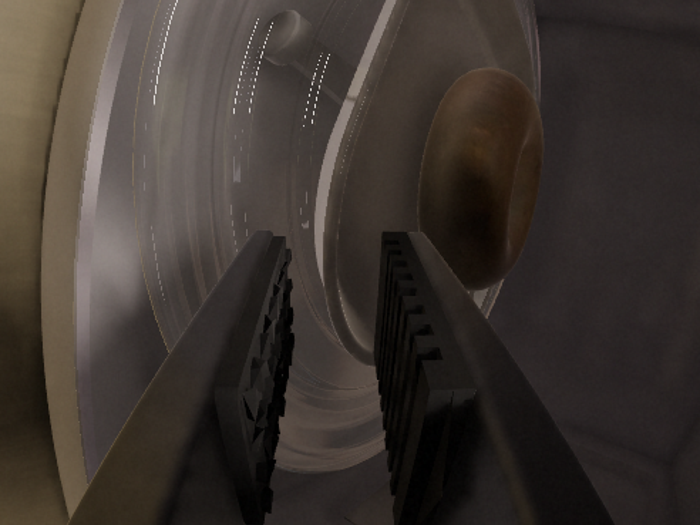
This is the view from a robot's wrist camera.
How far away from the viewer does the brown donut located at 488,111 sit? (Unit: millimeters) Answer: I'd say 108 millimeters.
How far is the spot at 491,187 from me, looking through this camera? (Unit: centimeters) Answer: 11.1 centimeters from the camera.
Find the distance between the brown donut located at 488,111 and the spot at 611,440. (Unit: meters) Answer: Estimated: 0.235 meters.
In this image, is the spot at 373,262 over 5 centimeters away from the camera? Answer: yes
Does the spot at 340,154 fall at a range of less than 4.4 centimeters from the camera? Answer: no
